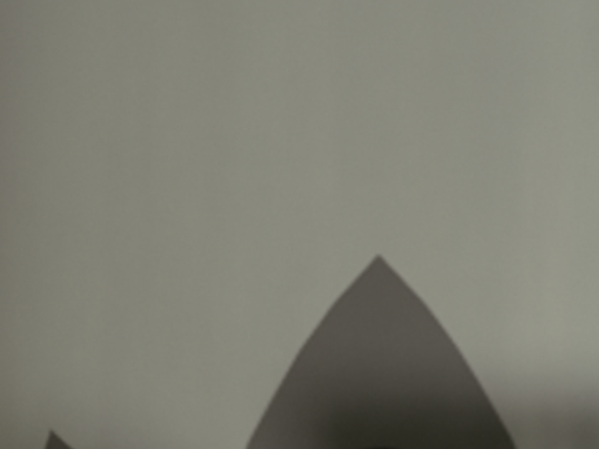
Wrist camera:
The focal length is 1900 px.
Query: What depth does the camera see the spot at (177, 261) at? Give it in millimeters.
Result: 122
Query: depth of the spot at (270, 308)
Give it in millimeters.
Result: 121
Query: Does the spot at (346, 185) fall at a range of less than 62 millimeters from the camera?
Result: no
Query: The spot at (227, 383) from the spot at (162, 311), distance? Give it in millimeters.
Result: 6
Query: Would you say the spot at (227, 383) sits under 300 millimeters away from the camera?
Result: yes
